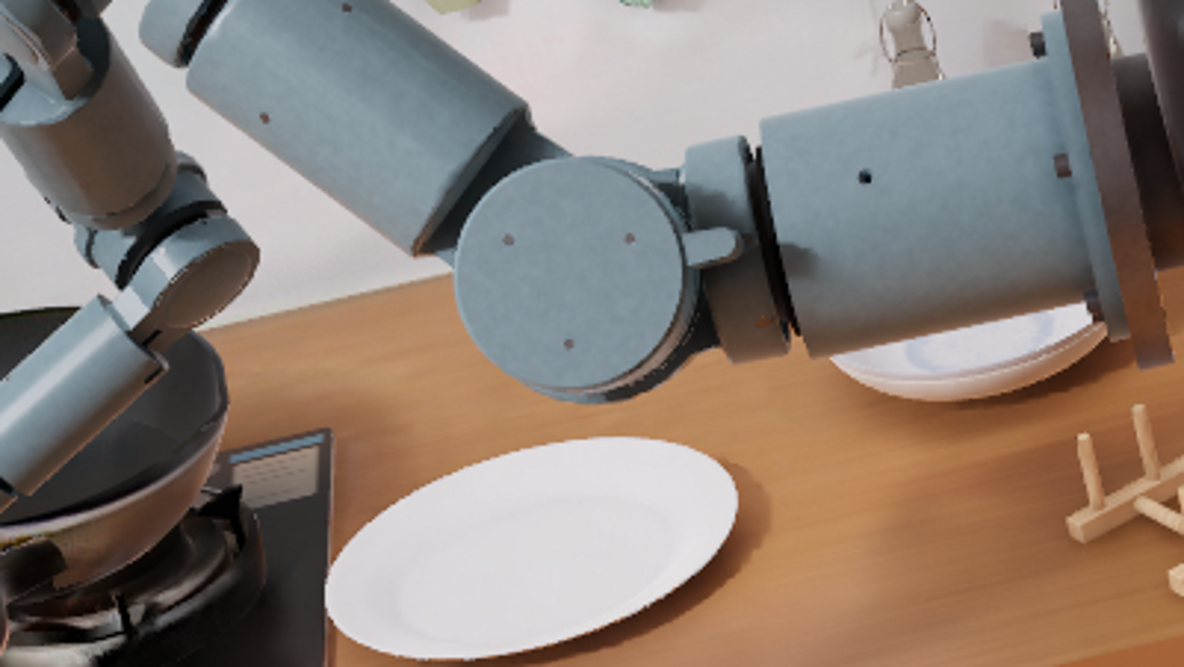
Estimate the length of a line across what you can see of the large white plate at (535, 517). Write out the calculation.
True size: about 25.3 cm
Edge pixels: (331, 615), (731, 482)
Size in the image = sqrt((731 - 331)^2 + (615 - 482)^2) = 422 px
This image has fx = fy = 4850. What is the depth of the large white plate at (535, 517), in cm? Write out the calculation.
Depth = focal length * true size / size in the image = 4850 * 25.3 / 422 = 290.8 cm
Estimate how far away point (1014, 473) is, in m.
2.934
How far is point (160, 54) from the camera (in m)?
2.055
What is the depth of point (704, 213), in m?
1.955
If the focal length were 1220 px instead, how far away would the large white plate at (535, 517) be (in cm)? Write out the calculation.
Depth = focal length * true size / size in the image = 1220 * 25.3 / 422 = 73.1 cm
